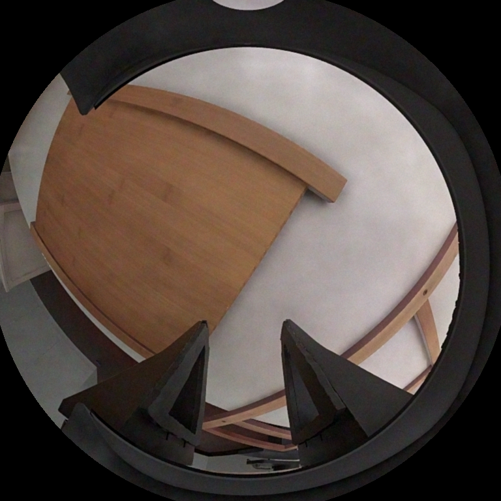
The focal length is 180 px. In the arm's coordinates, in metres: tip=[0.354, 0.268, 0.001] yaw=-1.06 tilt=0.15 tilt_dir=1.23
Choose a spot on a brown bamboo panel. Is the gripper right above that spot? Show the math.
Brown bamboo panel: at (170, 229)
Where the gripper would land: (249, 300)
Error right in the image: about -0.050 m
Error up in the image: about 0.052 m
Image right, in the arm's axes = (cos(yaw), sin(yaw)) = (cos(-1.06), sin(-1.06)) = (0.489, -0.872)
Image up, in the arm's axes = (-sin(yaw), cos(yaw)) = (0.872, 0.489)
Move = error right * image right + error up * image up = -0.050 * (0.489, -0.872) + 0.052 * (0.872, 0.489) = (0.021, 0.069) m
New position = tip + move = (0.354, 0.268) + (0.021, 0.069) = (0.375, 0.337) m
Length of the move = sqrt(0.021^2 + 0.069^2) = 0.072 m
Lined up (within 0.02 m)? 0.072 >= 0.02, so no
